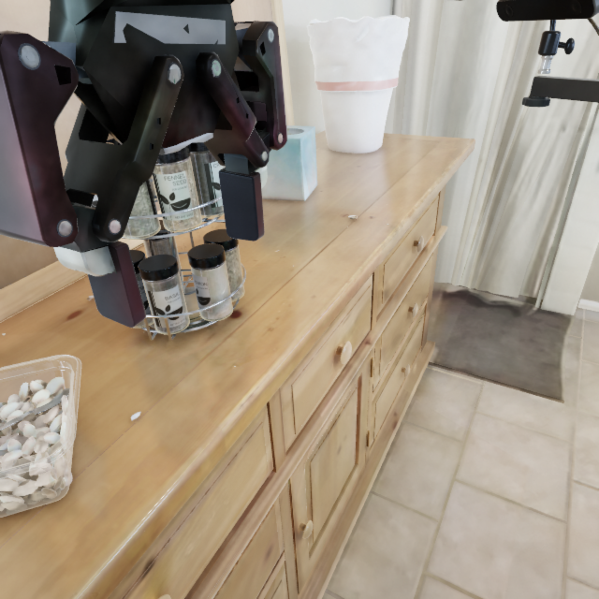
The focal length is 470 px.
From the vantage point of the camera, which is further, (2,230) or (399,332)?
(399,332)

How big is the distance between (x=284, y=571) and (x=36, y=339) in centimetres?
63.1

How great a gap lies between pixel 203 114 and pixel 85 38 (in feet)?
0.18

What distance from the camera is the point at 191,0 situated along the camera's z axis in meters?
0.17

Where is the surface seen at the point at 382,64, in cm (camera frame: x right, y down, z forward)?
(20.8, -59.1, 116.9)

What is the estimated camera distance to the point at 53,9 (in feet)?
0.48

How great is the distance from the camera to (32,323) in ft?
2.09

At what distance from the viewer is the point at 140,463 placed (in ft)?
1.41

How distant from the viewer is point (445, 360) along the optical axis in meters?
1.84

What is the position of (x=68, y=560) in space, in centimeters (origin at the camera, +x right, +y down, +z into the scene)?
(-17.6, 19.9, 35.5)

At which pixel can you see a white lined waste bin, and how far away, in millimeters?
(360, 106), 1226 millimeters

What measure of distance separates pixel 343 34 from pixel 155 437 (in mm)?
1056

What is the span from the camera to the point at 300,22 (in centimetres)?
134.7

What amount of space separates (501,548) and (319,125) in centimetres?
138.7

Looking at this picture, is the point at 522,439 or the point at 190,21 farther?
the point at 522,439

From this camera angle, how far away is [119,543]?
14.40 inches

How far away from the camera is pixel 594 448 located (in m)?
1.48

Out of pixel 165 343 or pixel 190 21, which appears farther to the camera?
pixel 165 343
